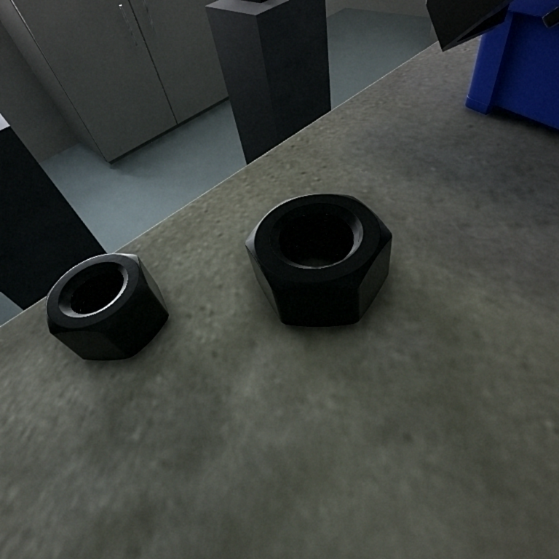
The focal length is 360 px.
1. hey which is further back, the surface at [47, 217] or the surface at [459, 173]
the surface at [47, 217]
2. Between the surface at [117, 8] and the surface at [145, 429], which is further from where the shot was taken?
the surface at [117, 8]
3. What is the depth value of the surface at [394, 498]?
about 11 centimetres
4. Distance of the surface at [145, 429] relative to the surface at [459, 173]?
about 20 centimetres
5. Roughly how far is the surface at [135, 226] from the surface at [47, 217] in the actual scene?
about 100 centimetres
